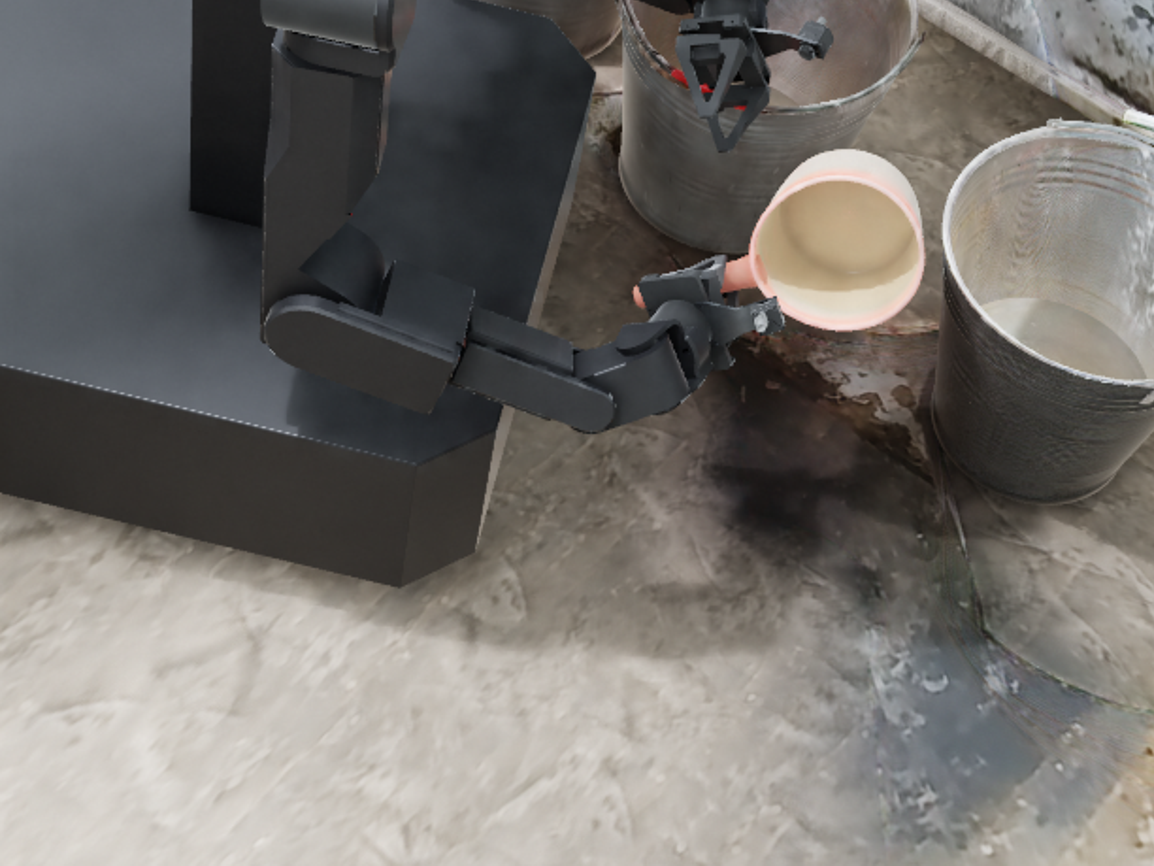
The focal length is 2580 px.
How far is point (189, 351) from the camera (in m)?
2.397
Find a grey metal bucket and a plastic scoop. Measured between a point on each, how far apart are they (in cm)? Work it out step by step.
Grey metal bucket: at (1070, 251), depth ≈ 281.3 cm
Plastic scoop: at (868, 229), depth ≈ 251.7 cm
Offset across the image ≈ 23.7 cm
Depth offset = 281.3 - 251.7 = 29.6 cm
Straight-line distance = √(offset across the image² + depth offset²) = √(23.7² + 29.6²) = 37.9 cm
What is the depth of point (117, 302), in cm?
241.6
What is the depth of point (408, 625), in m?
2.556
